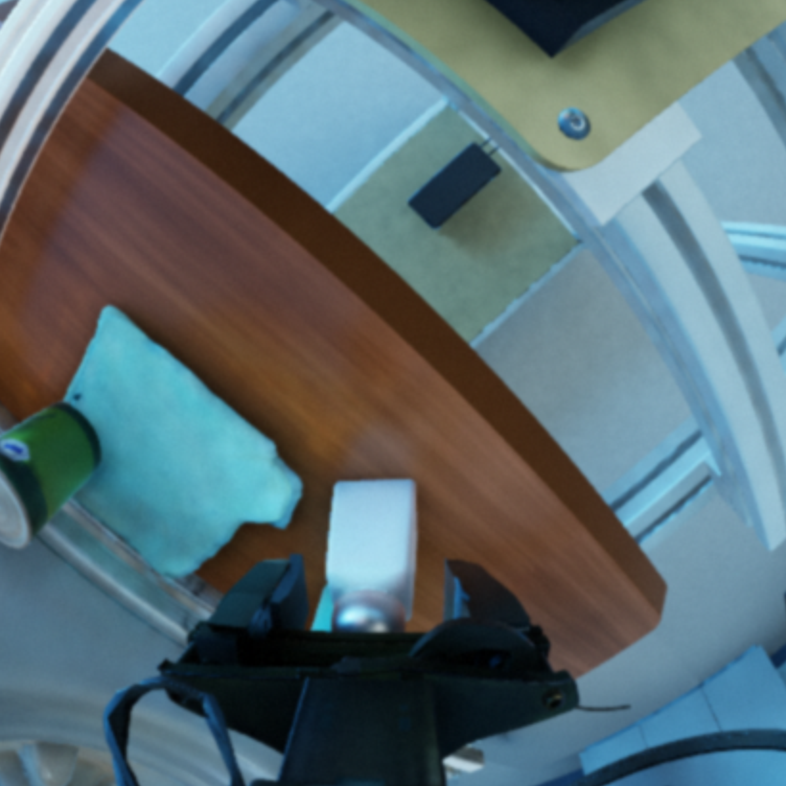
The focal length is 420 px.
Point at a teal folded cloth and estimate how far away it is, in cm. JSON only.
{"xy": [192, 489], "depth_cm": 17.9}
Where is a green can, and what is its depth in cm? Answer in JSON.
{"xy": [16, 474], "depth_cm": 11.6}
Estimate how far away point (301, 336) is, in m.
0.157
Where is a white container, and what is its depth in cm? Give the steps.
Pixel: (363, 524)
Opposite edges: (328, 550), (416, 550)
Size in pixels = 416 - 328 = 88 px
Physical size ~ 3.2 cm
Distance = focal length * physical size / size in pixels = 420 * 3.2 / 88 = 15.3 cm
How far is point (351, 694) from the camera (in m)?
0.076
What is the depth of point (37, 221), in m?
0.129
